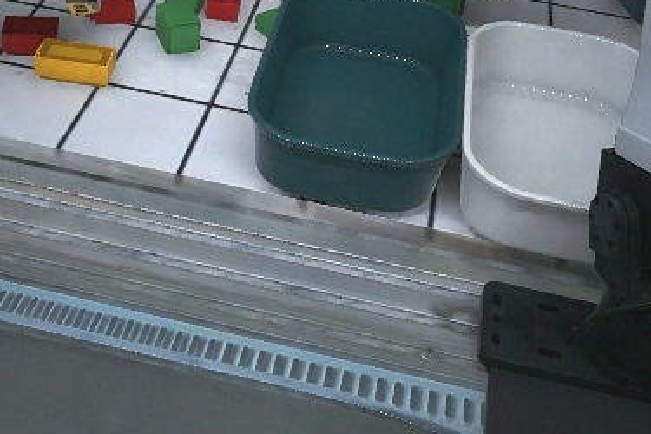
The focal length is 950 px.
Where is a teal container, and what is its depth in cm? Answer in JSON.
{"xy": [348, 59], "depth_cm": 89.6}
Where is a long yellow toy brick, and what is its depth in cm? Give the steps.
Location: (68, 56)
Endpoints: (34, 56), (114, 68)
Size in pixels = sqrt((114 - 34)^2 + (68 - 56)^2) = 81 px
Physical size ≈ 6.8 cm
Distance from the camera = focal length * physical size / size in pixels = 950 * 6.8 / 81 = 79.8 cm
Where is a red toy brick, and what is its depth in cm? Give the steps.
Location: (28, 37)
Endpoints: (2, 35), (57, 35)
Size in pixels = 57 - 2 = 55 px
Physical size ≈ 4.8 cm
Distance from the camera = focal length * physical size / size in pixels = 950 * 4.8 / 55 = 82.9 cm
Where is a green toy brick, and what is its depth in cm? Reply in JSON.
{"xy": [170, 21], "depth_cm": 86.8}
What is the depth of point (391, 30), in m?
0.892
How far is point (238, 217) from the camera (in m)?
0.746
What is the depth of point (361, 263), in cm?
69.3
